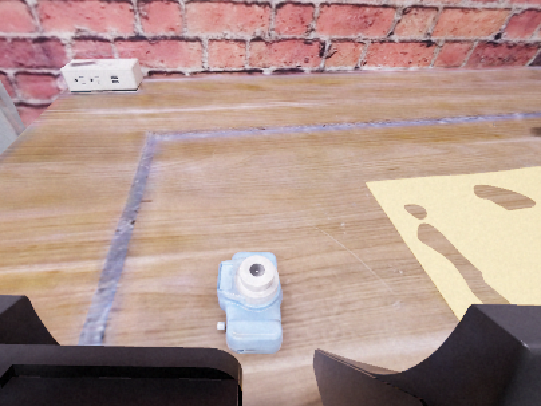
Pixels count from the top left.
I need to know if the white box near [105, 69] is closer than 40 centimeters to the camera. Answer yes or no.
no
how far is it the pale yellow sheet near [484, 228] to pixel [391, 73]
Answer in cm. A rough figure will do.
53 centimeters
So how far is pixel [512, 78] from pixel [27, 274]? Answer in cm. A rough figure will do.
104 centimeters
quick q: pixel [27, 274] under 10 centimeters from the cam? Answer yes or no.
no
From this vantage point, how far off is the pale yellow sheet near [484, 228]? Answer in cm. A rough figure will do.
32 centimeters
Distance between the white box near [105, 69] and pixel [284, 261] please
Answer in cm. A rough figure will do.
54 centimeters
